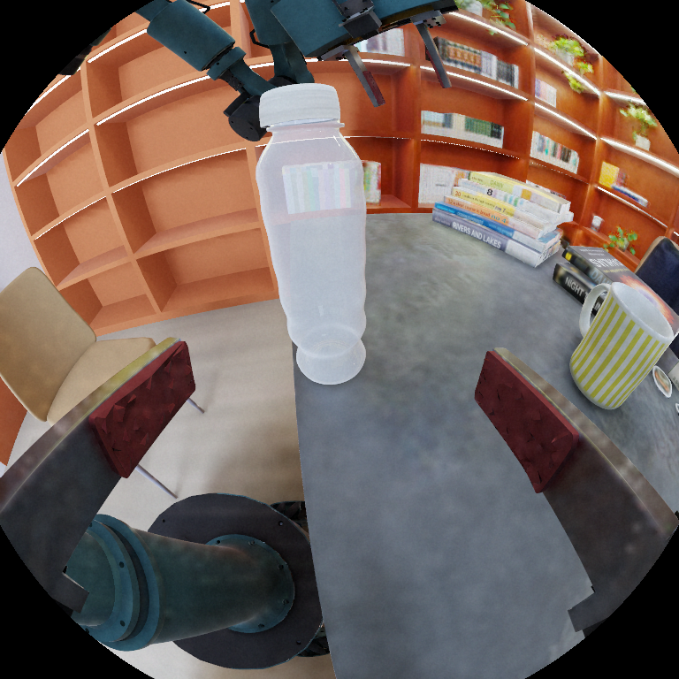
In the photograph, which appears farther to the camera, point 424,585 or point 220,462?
point 220,462

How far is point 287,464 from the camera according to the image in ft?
2.852

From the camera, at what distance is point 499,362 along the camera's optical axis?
0.062m

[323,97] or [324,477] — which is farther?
[324,477]

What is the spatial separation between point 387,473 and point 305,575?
1.657 ft

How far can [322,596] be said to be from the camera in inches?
3.79

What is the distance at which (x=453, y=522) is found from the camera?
12.2 centimetres

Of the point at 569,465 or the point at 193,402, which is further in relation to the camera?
the point at 193,402

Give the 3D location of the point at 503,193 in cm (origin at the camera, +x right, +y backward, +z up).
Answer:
(30.9, -38.3, 27.5)

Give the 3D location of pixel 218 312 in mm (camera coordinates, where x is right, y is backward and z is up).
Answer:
(-765, -1567, 171)

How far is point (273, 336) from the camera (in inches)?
54.09

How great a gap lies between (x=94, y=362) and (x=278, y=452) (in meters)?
0.773

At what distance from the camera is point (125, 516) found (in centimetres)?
64.3

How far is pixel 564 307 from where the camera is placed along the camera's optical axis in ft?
0.884

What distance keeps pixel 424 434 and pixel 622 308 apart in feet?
0.628

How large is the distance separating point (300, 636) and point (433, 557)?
541mm

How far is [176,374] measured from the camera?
0.063 meters
